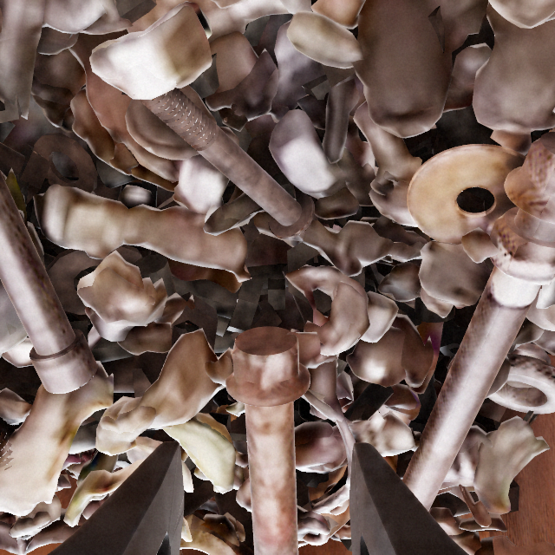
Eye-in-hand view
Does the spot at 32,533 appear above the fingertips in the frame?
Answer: no
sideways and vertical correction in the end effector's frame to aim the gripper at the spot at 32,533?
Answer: left: 2.4 inches, down: 2.0 inches
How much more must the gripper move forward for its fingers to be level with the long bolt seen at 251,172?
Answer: roughly 1.4 inches
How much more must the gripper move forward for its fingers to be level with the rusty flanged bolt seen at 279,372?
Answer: roughly 0.8 inches
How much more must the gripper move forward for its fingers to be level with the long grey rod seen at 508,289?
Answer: roughly 0.7 inches
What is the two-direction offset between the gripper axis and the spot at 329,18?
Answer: right: 0.4 inches, up: 2.7 inches
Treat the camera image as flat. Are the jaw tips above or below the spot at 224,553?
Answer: above
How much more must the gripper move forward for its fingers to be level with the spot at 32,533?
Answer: roughly 1.2 inches
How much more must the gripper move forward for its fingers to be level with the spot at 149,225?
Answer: roughly 1.6 inches
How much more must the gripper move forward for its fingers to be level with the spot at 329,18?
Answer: roughly 1.4 inches
